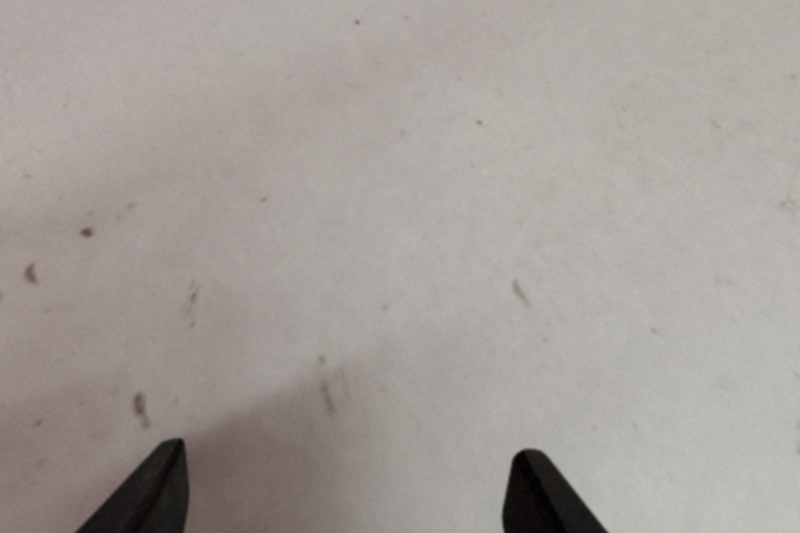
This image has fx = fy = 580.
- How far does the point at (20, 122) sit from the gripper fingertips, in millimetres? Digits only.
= 200
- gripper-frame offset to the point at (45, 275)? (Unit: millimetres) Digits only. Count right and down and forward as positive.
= -104, 27, 95
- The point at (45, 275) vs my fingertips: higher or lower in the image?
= higher
